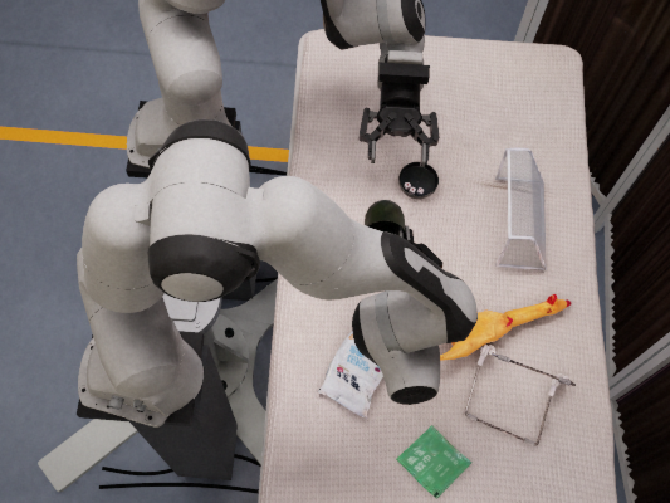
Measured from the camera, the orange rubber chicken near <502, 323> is 1.53 m away.
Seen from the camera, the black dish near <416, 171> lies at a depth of 1.71 m.
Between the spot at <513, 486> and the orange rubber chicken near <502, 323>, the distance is 0.29 m.
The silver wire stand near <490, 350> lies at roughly 1.50 m from the camera.
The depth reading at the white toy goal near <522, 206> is 1.55 m.
